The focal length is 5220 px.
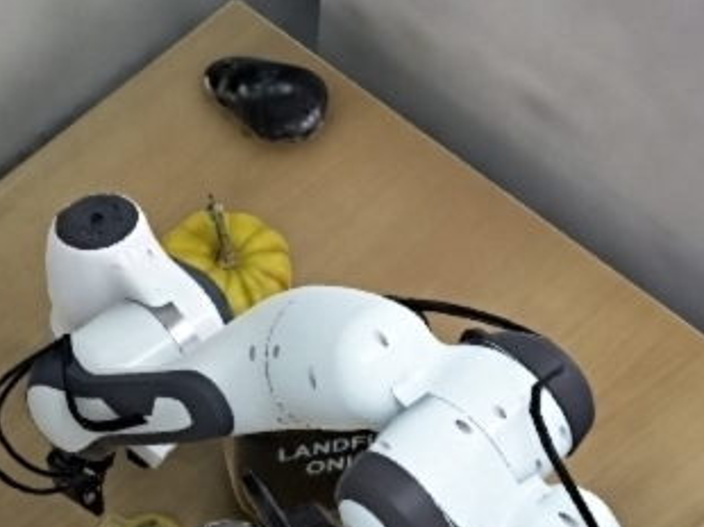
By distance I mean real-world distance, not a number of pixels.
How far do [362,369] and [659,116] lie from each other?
87.6 centimetres

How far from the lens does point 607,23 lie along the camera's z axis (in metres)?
4.68

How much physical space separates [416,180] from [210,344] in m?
0.89

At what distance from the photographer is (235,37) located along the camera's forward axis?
500.4cm

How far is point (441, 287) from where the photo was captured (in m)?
4.82

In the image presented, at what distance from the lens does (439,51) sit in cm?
490.5

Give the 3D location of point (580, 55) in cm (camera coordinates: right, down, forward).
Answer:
(20.7, -18.9, 474.2)

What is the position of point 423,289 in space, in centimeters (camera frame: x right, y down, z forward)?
(6.6, 2.4, 482.1)

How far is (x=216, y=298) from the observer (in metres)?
4.21

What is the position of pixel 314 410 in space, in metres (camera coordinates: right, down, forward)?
(-0.028, 0.111, 3.954)

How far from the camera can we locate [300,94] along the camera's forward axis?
4.92 metres

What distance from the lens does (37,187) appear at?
16.012 feet

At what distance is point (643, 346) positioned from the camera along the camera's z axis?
4.79 m

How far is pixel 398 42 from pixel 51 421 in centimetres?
89.2

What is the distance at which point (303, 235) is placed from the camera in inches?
191.19
